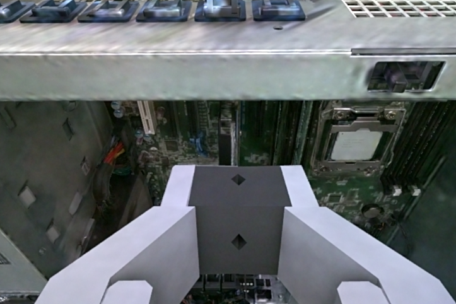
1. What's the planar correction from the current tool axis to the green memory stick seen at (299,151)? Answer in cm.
Right: 6.2 centimeters and down: 8.8 centimeters
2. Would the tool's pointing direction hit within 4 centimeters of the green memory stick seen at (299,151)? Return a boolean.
False
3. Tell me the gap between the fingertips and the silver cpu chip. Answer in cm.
Around 26.0 centimeters
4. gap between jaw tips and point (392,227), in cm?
Around 40.3 centimeters
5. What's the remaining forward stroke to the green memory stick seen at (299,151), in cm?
Around 18.4 centimeters
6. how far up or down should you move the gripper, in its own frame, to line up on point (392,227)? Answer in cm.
Down: 23.6 centimeters
